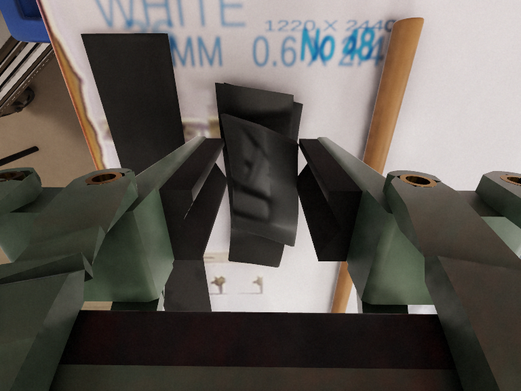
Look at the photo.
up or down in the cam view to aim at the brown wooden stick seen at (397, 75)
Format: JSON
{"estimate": "up"}
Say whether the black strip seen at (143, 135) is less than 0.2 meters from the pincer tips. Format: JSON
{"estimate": true}
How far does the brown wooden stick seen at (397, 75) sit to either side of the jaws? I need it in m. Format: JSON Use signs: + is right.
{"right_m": 0.058}
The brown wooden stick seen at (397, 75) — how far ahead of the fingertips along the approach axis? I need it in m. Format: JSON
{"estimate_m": 0.015}
